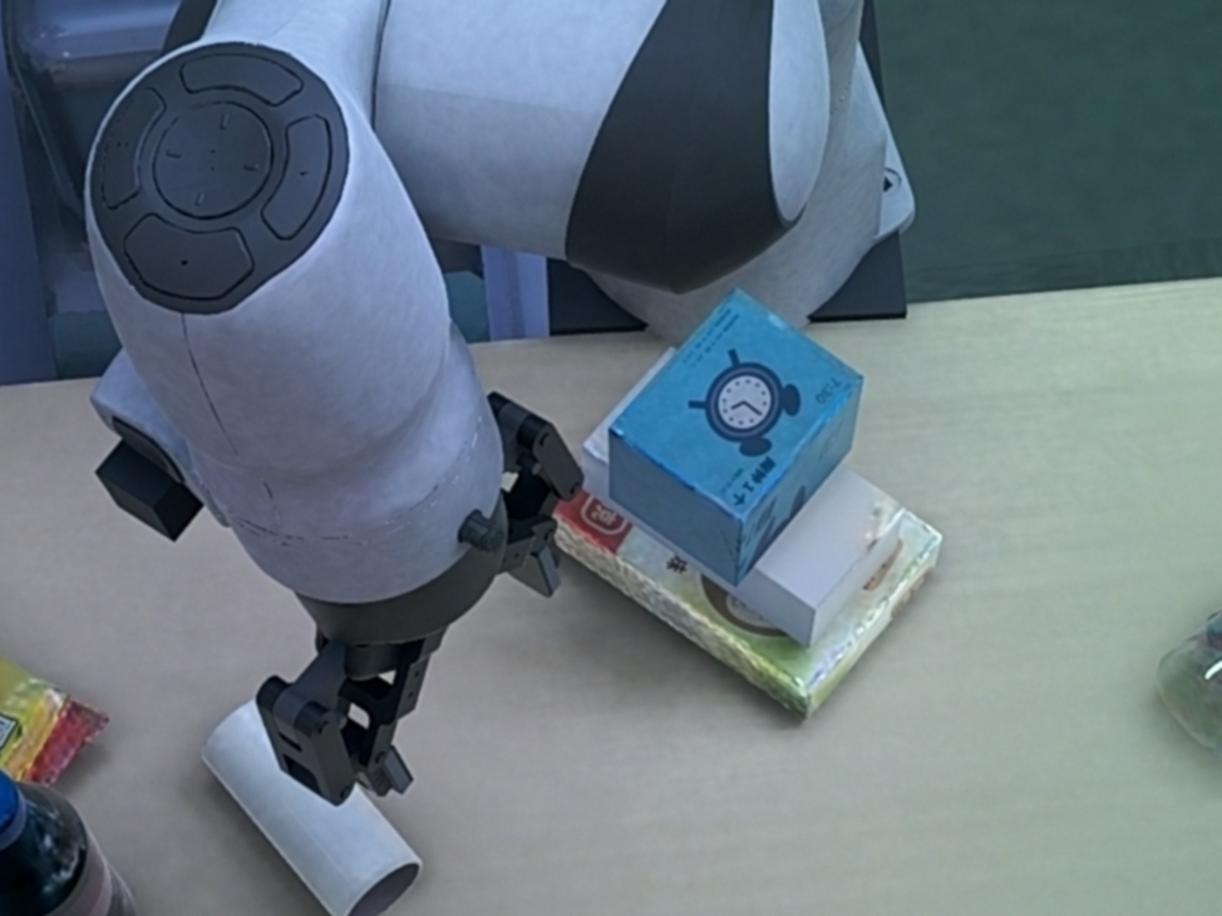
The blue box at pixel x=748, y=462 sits 1.025 metres from the camera.
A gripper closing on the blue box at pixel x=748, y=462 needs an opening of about 0.104 metres.
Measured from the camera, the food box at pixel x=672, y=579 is 1.123 metres away.
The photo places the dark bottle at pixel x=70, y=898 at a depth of 1.006 metres.
